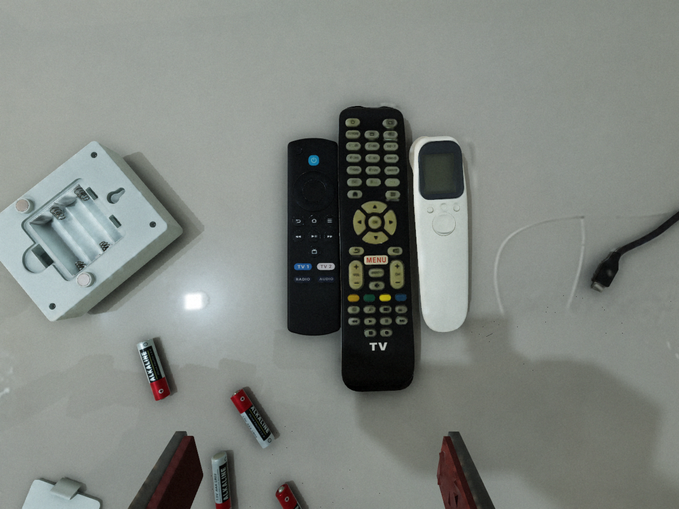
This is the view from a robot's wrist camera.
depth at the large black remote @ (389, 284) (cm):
20.9
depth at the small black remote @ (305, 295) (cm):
20.9
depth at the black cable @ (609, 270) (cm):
22.5
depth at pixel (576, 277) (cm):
23.4
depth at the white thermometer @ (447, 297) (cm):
20.6
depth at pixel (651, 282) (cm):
23.5
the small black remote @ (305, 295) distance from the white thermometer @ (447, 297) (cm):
10.0
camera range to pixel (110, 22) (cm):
23.8
